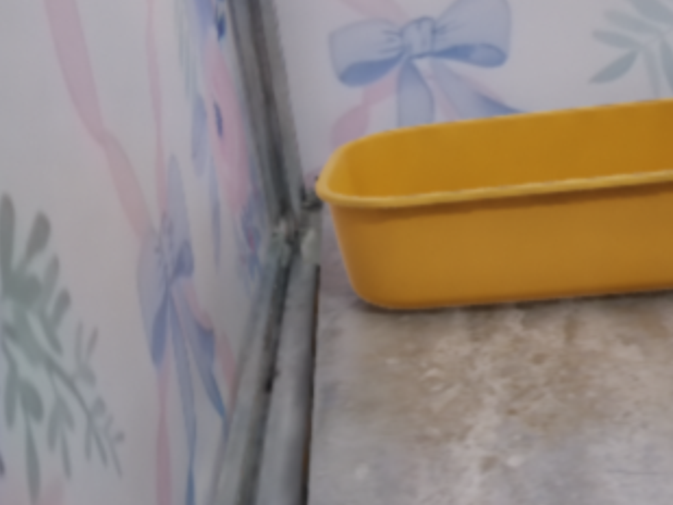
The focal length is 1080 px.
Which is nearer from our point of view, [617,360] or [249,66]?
[617,360]

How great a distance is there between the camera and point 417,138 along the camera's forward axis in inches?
26.21

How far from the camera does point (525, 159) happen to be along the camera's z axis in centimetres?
66.0

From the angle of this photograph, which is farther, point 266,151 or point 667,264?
point 266,151

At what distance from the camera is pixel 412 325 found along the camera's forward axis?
1.774 feet

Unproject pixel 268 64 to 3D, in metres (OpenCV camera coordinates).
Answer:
(-0.052, -0.144, 0.822)

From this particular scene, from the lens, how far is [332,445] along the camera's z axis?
17.10 inches

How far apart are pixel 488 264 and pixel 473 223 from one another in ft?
0.08

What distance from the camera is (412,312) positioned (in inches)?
21.94

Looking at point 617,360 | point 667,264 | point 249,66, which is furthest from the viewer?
point 249,66

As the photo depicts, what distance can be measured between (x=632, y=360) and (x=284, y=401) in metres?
0.19

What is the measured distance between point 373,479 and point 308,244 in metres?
0.38

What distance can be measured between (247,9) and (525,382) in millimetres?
445

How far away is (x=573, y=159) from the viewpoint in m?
0.66

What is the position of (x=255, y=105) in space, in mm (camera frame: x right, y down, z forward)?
(-62, -114, 832)

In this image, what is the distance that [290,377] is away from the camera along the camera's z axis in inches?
23.57

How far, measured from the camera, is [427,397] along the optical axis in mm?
463

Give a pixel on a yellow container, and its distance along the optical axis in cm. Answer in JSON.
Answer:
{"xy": [395, 214], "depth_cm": 52.5}
